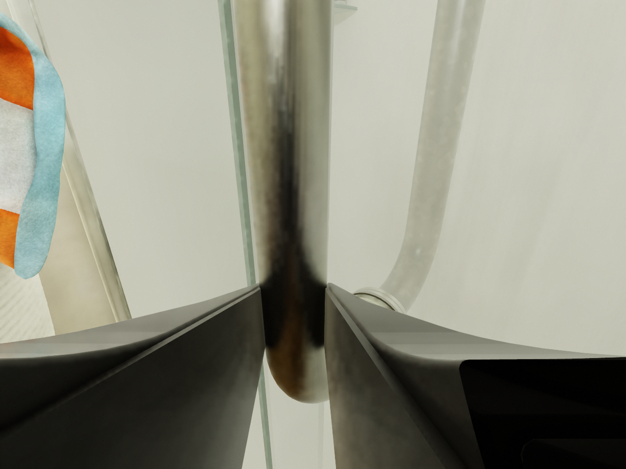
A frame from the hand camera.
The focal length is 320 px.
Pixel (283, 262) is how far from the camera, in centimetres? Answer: 7.5 cm
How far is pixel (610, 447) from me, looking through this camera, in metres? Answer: 0.016 m
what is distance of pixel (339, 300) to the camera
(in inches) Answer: 2.5 in
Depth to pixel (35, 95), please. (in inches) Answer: 11.7 in
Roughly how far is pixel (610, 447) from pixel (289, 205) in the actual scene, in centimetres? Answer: 5.9 cm
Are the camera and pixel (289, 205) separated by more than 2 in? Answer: yes
